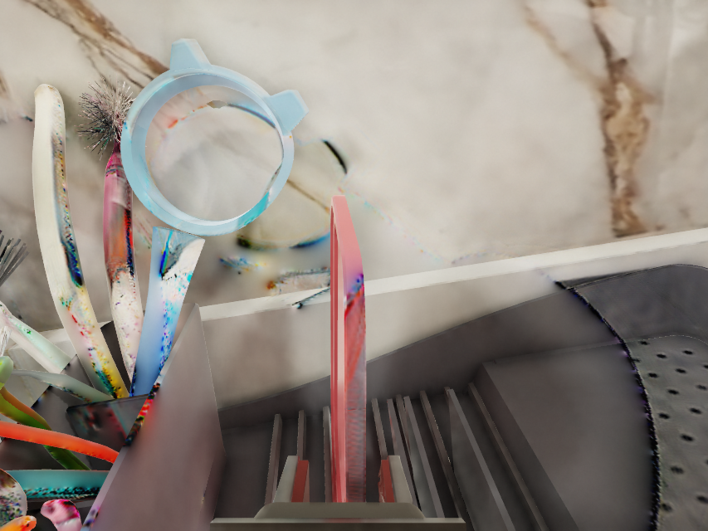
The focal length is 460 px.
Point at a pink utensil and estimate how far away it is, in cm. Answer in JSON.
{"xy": [56, 511], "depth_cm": 18.2}
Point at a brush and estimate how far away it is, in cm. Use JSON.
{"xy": [129, 325], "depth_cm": 28.1}
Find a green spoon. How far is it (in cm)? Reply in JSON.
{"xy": [7, 406], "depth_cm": 18.2}
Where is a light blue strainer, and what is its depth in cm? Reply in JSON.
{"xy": [192, 178], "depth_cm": 31.0}
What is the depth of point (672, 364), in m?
0.318
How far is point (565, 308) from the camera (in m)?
0.344
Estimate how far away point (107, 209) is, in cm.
28.3
